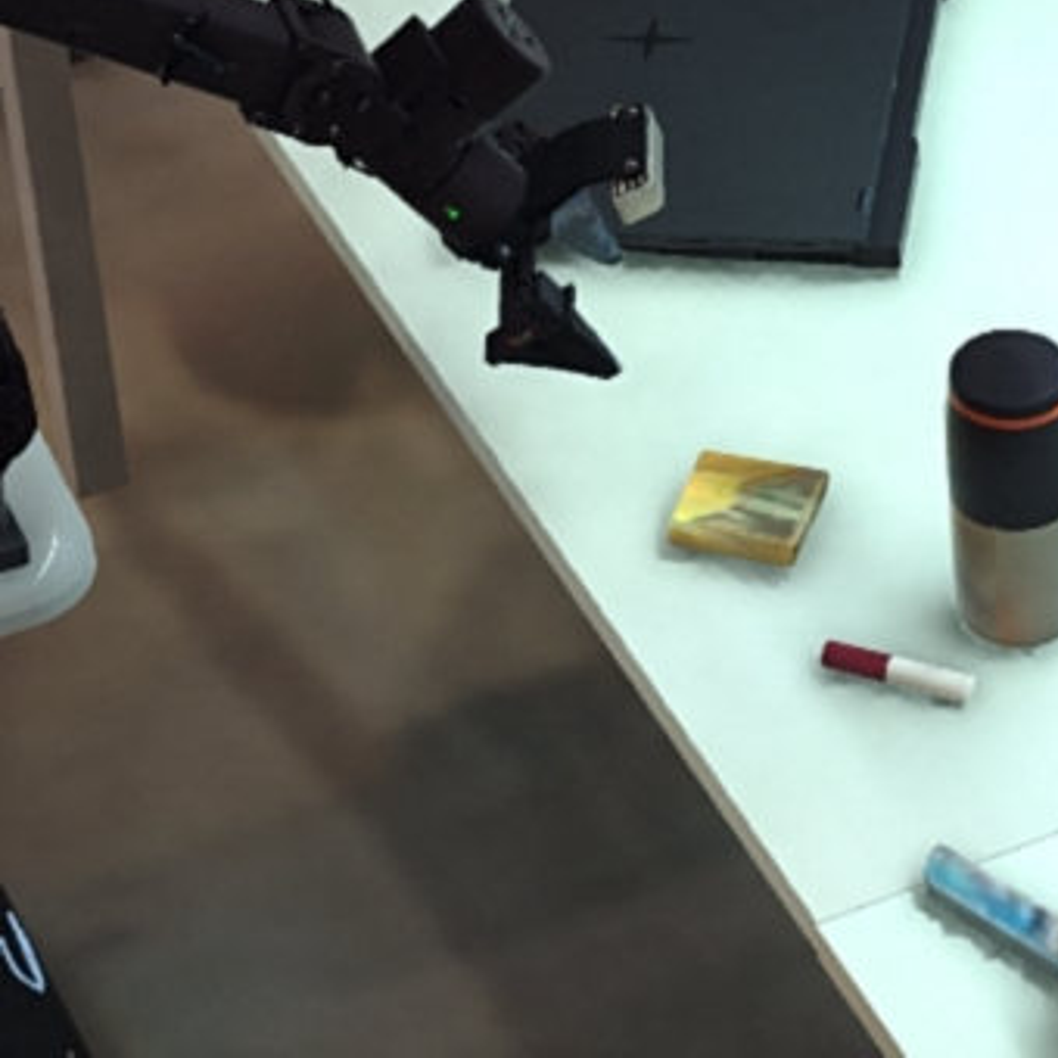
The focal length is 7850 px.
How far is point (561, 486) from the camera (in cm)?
443.2
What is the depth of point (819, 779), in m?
4.246
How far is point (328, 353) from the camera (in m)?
5.666
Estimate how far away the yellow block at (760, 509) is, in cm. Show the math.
Real span ≈ 7.8 cm
Opposite edges: (682, 494), (814, 520)
Span in pixels = √((814 − 682)² + (520 − 494)²) = 135 px
Distance = focal length × real span / span in pixels = 7850 × 7.8 / 135 = 453.6 cm
